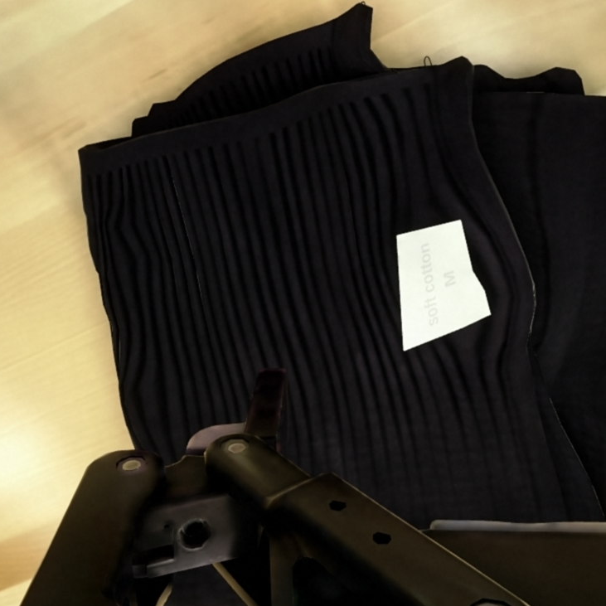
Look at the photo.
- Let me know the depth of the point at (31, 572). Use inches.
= 11.9
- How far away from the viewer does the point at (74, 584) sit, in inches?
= 3.1
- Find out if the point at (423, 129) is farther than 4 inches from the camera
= Yes
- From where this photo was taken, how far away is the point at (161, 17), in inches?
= 8.7
